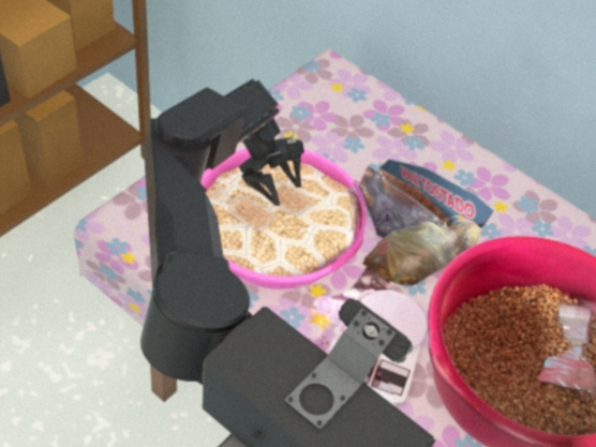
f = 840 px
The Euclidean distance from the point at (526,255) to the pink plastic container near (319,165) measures 0.5 metres.
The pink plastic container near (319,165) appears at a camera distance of 1.8 metres.
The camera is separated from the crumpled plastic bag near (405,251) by 1.7 metres.
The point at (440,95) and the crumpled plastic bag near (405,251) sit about 0.7 metres from each other.
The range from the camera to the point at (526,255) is 1.6 metres.
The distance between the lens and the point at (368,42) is 2.3 metres.
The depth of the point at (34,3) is 2.4 metres.
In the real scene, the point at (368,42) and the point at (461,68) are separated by 0.3 metres, point to point.
